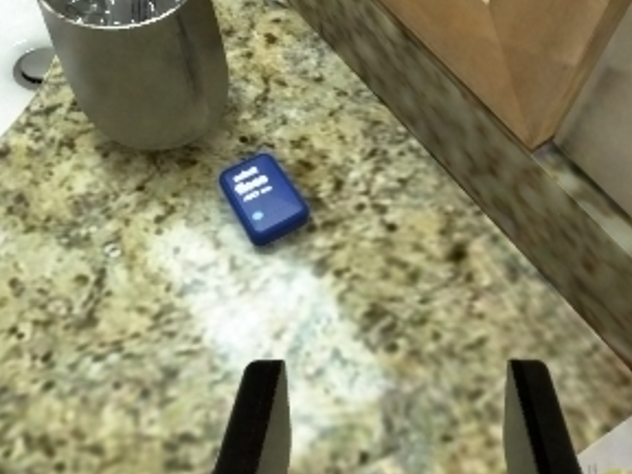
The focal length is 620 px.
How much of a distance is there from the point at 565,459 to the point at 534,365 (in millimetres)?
19

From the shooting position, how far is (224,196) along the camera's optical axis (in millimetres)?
382

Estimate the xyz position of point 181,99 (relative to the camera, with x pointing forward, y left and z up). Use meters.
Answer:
(0.350, 0.073, 0.076)

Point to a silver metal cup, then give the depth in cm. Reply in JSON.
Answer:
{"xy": [165, 80], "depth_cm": 33.4}

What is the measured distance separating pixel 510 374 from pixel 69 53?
29.3cm

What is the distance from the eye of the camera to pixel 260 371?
10.4 cm

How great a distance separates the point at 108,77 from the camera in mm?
327

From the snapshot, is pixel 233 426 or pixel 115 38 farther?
pixel 115 38

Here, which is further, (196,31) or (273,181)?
(273,181)

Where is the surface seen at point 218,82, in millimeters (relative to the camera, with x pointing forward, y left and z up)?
(368, 56, 90)

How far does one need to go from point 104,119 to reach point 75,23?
0.069 metres

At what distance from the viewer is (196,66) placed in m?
0.341

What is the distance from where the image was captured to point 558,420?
9.0 centimetres

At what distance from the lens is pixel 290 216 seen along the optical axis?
14.32 inches

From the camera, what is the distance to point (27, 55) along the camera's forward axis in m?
0.627

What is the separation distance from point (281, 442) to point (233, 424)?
1.4 centimetres

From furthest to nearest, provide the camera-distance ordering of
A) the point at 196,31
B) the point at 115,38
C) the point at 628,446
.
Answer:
the point at 196,31 > the point at 115,38 > the point at 628,446

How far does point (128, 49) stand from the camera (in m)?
0.311
